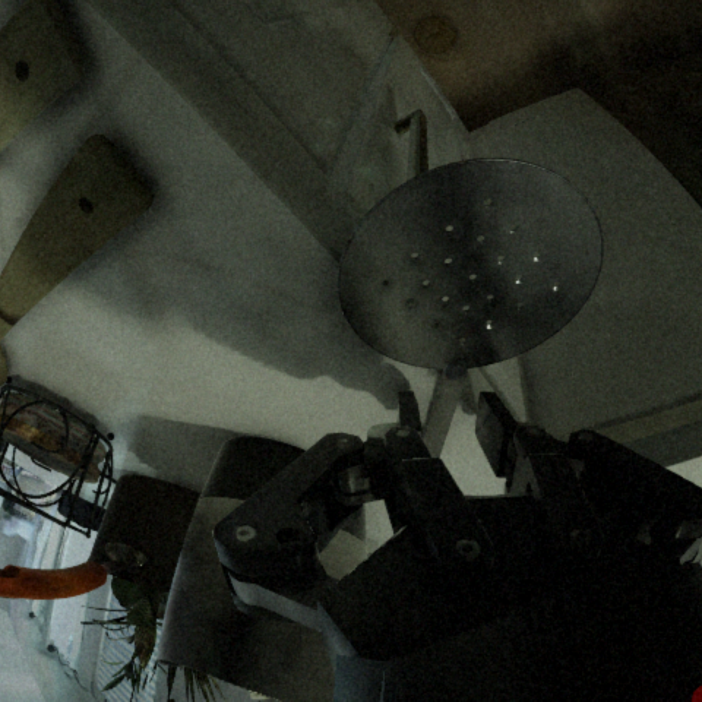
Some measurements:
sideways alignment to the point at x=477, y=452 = right: 0.028m
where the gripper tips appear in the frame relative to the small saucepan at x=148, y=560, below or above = above
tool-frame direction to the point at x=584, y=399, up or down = down
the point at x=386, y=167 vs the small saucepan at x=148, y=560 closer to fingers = the point at x=386, y=167
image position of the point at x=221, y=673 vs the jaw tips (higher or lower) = lower
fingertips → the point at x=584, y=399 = 0.226m
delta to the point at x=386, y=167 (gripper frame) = left: 0.023m / up: 0.123m / forward: 0.110m
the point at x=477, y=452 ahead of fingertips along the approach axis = 0.034m
